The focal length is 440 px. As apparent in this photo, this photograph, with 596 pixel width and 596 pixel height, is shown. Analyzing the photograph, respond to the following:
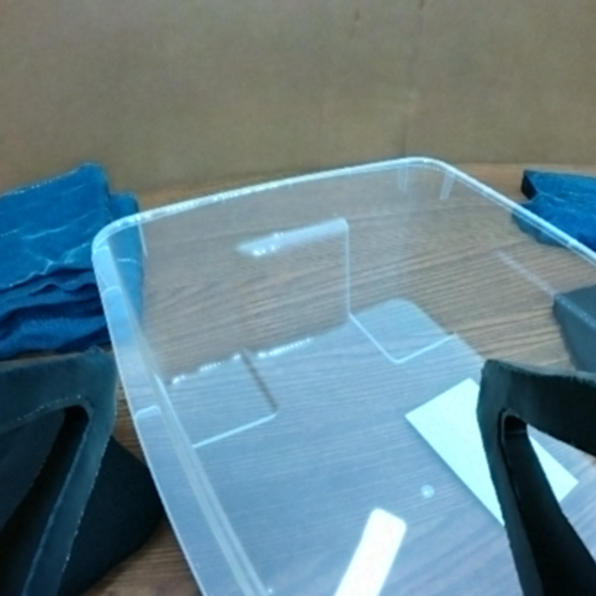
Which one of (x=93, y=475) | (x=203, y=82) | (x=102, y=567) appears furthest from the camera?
(x=203, y=82)

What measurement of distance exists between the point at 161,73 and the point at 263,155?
19.2 cm

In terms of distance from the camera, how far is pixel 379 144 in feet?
2.16

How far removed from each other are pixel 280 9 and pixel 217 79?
5.00 inches

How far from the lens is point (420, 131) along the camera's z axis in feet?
2.17

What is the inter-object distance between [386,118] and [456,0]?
225 millimetres

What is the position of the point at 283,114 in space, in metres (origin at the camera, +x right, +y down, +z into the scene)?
(-0.023, -0.262, 0.591)

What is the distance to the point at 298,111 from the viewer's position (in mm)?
594

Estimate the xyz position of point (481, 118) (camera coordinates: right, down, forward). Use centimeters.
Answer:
(31.3, -31.0, 66.9)

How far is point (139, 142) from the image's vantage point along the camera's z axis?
56.0 cm

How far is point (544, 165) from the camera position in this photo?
75.2cm

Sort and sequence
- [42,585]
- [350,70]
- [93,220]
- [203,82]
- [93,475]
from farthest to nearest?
[350,70]
[203,82]
[93,220]
[93,475]
[42,585]

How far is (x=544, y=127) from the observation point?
0.71 m

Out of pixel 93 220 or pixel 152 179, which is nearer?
pixel 93 220

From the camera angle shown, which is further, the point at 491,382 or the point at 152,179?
the point at 152,179

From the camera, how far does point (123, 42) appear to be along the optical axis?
0.47 m

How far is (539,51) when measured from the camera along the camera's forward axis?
1.988 feet

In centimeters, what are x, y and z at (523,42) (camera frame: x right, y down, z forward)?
(37.7, -43.7, 59.1)

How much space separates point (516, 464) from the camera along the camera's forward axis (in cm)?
7.3

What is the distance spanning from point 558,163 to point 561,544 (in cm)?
92.3

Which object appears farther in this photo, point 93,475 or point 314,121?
point 314,121

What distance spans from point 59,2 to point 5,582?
0.60 meters

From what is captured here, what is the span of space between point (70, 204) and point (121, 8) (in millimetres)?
258
